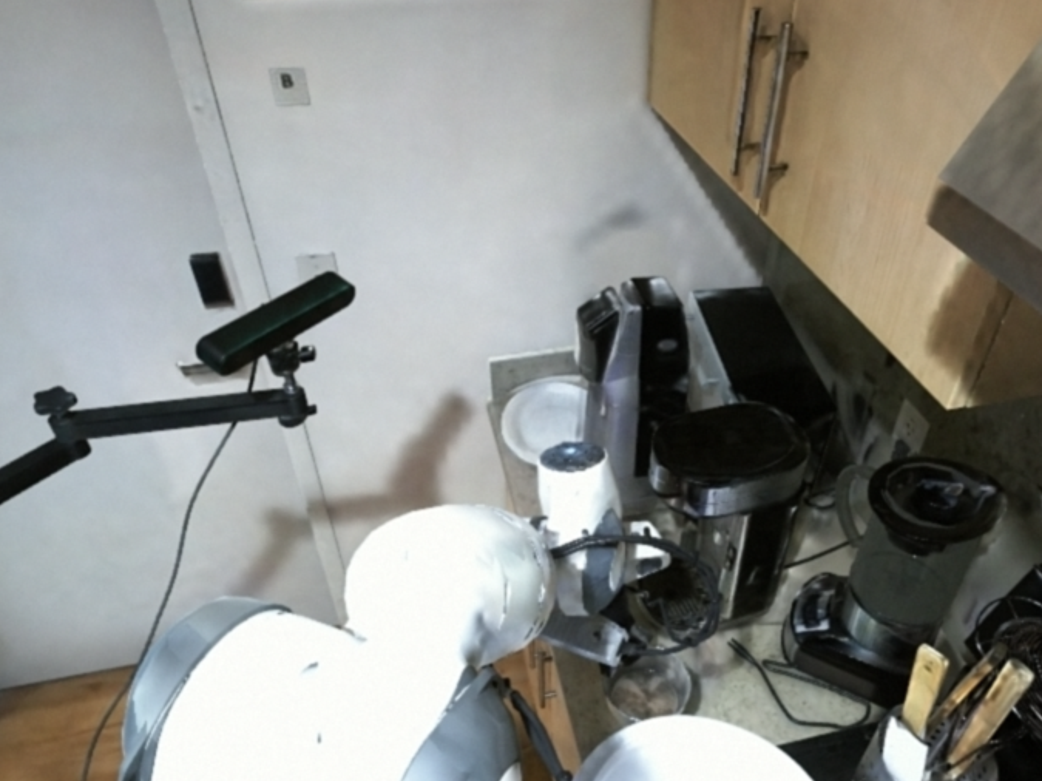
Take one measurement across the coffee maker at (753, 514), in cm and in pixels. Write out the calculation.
Actual size ≈ 27.8 cm
Edges: (703, 409), (782, 572)
Size in the image = √((782 - 703)² + (572 - 409)²) = 181 px
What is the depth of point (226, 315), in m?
1.572
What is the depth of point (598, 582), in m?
0.759
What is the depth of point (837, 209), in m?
0.826
